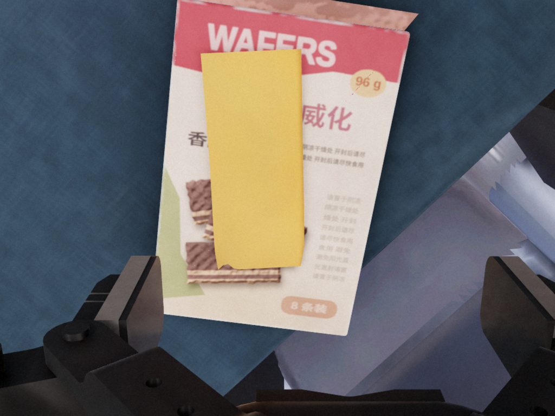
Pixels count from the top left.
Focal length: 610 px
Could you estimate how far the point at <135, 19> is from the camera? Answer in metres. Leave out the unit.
0.293
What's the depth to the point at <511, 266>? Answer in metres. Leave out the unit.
0.149
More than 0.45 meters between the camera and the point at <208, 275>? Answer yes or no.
no
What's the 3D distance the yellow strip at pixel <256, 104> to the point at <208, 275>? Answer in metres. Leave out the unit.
0.088
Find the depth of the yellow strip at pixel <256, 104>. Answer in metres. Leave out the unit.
0.274
